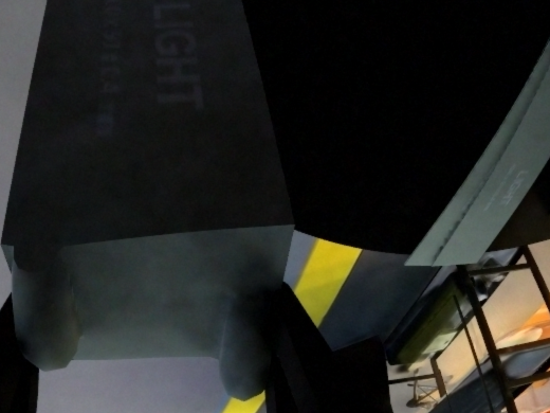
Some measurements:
Depth check: is the spot at pixel <152, 30> in front of the spot at pixel <499, 268> from the camera's point of view?
(A) Yes
(B) No
Answer: A
As seen in the photo, which lies farther from the camera: the pale green strip at <127, 61> or the spot at pixel <470, 19>?
(A) the pale green strip at <127, 61>
(B) the spot at pixel <470, 19>
Answer: B
For this image, is the spot at pixel <474, 202> less than 60 cm away from the camera?
(A) Yes
(B) No
Answer: A
Check: the spot at pixel <333, 49> nearer than 21 cm to camera?
(A) Yes
(B) No
Answer: B
Would you say the spot at pixel <70, 221> lies more than 20 cm from where the camera is?
(A) Yes
(B) No
Answer: B
